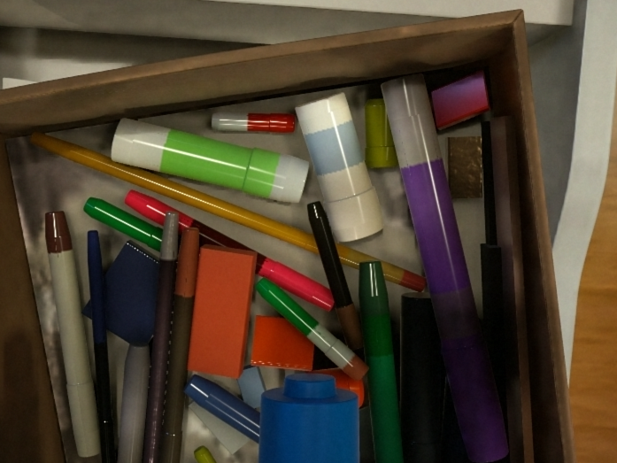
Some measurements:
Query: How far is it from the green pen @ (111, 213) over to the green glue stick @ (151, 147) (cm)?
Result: 3.4 centimeters
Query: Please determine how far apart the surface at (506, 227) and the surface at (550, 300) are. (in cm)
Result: 6.0 centimeters
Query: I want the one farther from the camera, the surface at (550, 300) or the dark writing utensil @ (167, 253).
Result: the dark writing utensil @ (167, 253)
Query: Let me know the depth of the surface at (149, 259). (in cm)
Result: 33.1 centimeters
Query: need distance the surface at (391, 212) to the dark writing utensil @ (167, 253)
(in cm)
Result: 9.4 centimeters
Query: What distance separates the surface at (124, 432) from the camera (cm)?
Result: 33.2 centimeters
